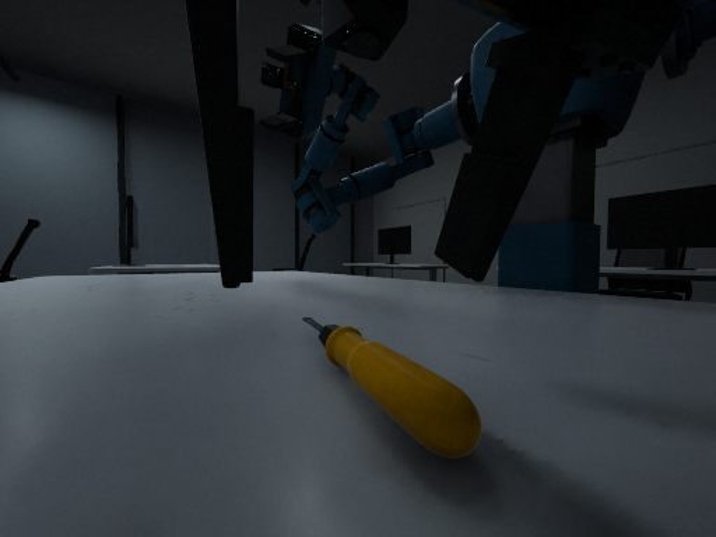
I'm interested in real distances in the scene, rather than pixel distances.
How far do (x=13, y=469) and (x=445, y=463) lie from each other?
10.4 centimetres

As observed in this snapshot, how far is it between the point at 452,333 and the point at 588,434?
0.112m

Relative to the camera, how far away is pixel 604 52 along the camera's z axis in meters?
0.072

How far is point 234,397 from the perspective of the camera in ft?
0.334

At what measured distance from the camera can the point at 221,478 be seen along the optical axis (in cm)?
6.4

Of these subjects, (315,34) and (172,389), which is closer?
(172,389)

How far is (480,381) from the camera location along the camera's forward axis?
0.117 m

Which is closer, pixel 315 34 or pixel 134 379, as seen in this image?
pixel 134 379

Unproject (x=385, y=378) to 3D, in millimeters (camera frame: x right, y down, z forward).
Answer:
(8, 34, 86)

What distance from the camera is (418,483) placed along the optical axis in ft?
0.207

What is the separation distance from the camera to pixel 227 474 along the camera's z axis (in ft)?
0.215

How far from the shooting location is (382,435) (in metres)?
0.080

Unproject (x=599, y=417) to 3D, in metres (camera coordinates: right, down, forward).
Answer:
(0.078, 0.048, 0.090)

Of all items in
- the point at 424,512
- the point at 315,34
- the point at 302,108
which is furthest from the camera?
the point at 302,108

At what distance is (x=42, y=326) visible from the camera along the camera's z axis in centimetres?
20.9

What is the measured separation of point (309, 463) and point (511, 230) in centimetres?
61.0

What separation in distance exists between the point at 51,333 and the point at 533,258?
65.0 centimetres

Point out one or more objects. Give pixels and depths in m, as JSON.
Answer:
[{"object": "yellow screwdriver handle", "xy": [425, 406], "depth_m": 0.070}]
